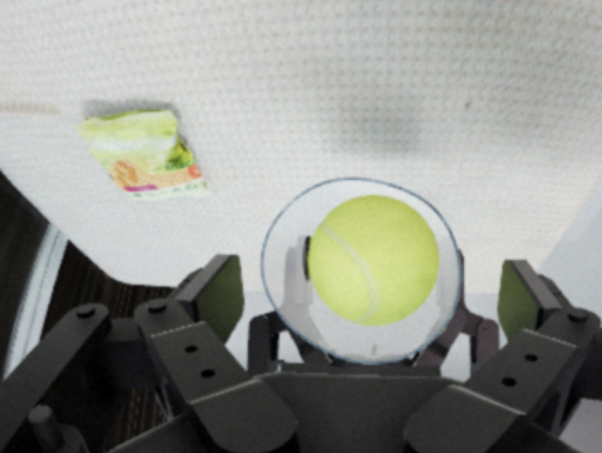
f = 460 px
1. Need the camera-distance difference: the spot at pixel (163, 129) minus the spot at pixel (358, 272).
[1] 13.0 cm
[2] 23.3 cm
1
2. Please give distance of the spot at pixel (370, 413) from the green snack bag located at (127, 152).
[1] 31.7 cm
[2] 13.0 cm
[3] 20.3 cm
1
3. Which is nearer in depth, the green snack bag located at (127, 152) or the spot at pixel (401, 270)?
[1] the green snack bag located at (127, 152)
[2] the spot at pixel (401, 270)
2
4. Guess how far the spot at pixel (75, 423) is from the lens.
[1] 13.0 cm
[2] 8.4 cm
2
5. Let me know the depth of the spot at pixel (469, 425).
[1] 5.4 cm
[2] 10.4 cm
1
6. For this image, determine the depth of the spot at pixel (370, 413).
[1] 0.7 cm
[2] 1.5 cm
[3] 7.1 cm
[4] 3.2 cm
3
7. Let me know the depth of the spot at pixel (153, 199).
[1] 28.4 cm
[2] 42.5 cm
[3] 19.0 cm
2
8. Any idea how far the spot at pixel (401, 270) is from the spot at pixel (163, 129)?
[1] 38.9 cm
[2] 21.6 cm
2
